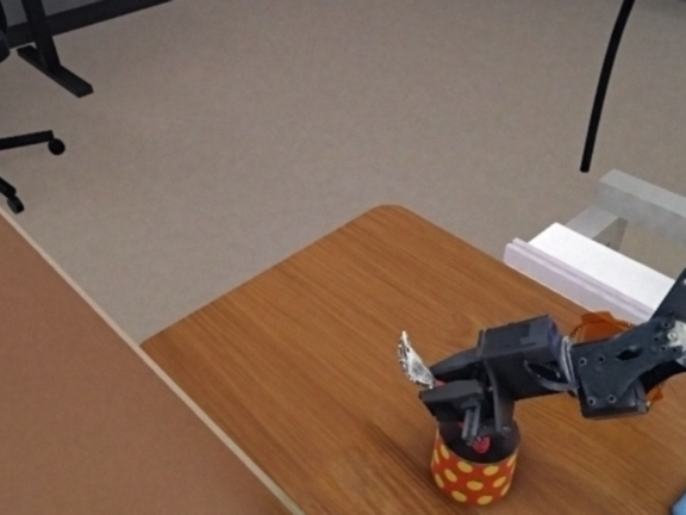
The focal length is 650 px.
**distance camera the fork at 417,370**
47.6 cm.

**Is the point at 337,374 in excess of 30 cm from the lens? Yes or no?**
Yes.

**Depth reading at the point at 584,388?**
40.4 cm.

**In this picture, how far from the camera is the point at 606,470?**
53.9 cm.

**Tell me if the point at 611,59 is farther away than the point at 467,464. Yes or no?**
Yes.

